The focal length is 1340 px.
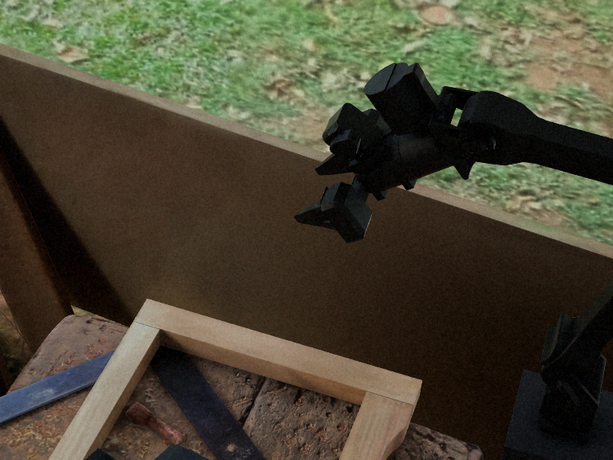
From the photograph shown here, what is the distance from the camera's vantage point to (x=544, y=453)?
5.583 feet

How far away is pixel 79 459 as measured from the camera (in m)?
1.601

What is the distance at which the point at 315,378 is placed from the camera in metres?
1.729

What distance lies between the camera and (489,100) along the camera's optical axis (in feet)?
4.833

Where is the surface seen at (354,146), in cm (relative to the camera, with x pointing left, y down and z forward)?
(-5.4, -9.3, 149.8)

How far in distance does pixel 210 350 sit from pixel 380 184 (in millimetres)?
371

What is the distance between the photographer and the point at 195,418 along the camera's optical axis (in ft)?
5.576

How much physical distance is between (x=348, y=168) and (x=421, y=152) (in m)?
0.162

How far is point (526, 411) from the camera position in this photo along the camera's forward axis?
1.751m

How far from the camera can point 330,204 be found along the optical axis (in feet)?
4.923

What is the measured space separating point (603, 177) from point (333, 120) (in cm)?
30.9

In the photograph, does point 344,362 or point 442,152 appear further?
point 344,362

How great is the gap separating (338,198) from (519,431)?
439 mm

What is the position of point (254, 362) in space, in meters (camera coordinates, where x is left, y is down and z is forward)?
(0.068, 0.173, 1.749)

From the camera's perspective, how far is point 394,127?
1.487 m

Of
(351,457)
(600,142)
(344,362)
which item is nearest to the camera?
(600,142)

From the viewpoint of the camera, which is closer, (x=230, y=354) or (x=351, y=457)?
(x=351, y=457)
